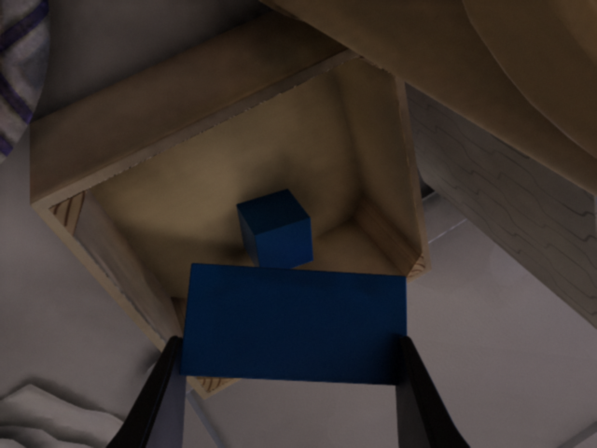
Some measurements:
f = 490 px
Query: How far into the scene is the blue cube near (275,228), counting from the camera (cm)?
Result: Around 23.2 centimetres.
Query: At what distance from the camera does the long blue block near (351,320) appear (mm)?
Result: Around 130 millimetres.
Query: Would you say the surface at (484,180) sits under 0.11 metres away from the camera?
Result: No.
